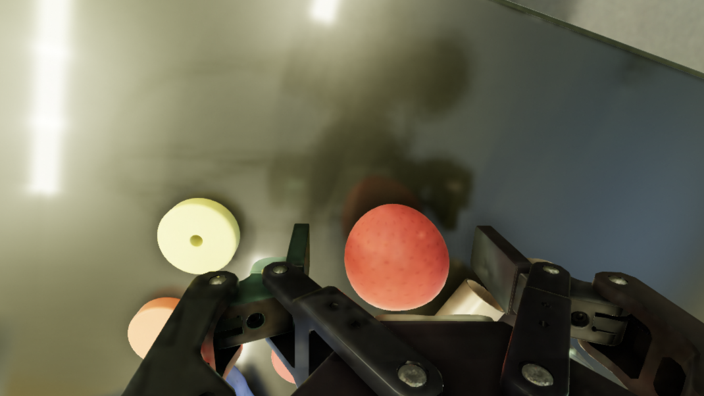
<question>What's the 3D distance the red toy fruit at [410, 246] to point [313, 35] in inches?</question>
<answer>About 3.9 inches apart.</answer>
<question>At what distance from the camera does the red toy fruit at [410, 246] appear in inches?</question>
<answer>It's 5.6 inches away.</answer>
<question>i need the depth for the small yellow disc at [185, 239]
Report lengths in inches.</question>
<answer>Maybe 6.6 inches.</answer>
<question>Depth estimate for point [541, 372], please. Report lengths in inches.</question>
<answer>It's roughly 2.9 inches from the lens.</answer>
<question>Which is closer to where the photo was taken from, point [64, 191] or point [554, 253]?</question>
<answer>The closer one is point [64, 191].</answer>
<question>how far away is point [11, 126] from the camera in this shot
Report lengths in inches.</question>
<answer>Point [11, 126] sits about 6.1 inches away.</answer>
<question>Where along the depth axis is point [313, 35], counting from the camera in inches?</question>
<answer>Somewhere near 6.0 inches.</answer>
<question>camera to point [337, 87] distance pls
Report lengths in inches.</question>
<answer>6.3 inches or so.</answer>
